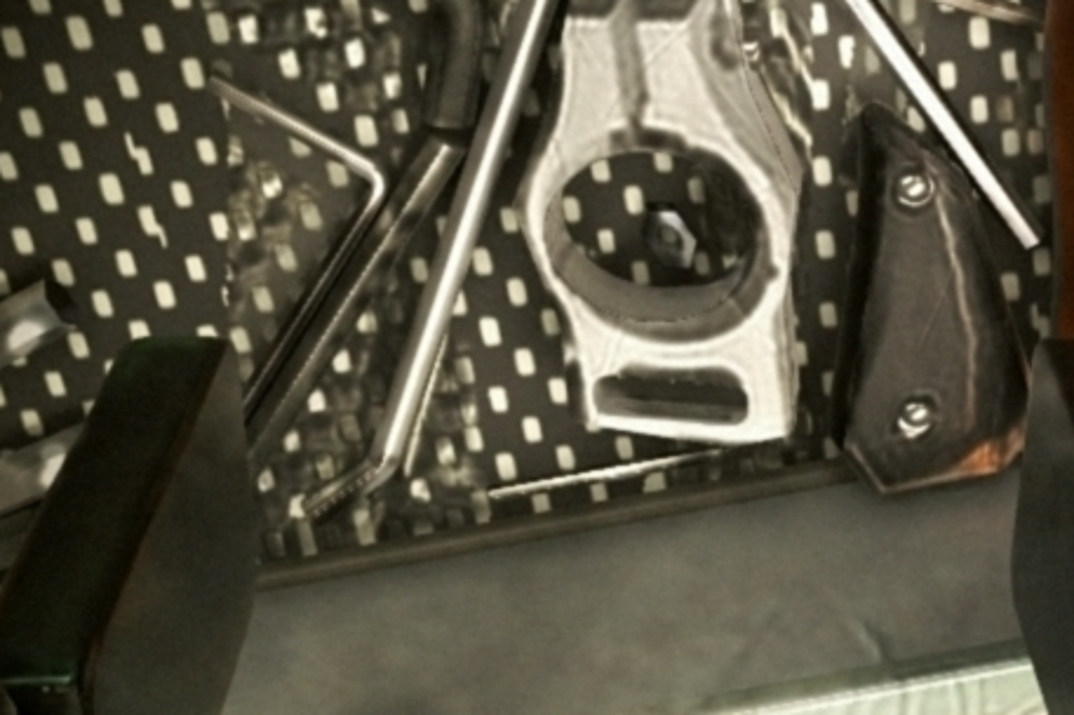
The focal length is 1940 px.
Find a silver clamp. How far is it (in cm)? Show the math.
Location: (640, 90)
Edges: (514, 194), (798, 200)
Apparent size = √((798 - 514)² + (200 - 194)²) = 284 px
True size ≈ 3.1 cm
Depth = focal length × true size / apparent size = 1940 × 3.1 / 284 = 21.2 cm
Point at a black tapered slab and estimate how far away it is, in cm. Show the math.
Location: (929, 313)
Edges: (843, 293), (1010, 310)
Apparent size = √((1010 - 843)² + (310 - 293)²) = 168 px
True size ≈ 1.9 cm
Depth = focal length × true size / apparent size = 1940 × 1.9 / 168 = 21.9 cm
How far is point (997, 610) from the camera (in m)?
0.212
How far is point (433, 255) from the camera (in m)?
0.226
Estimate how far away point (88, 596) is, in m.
0.103
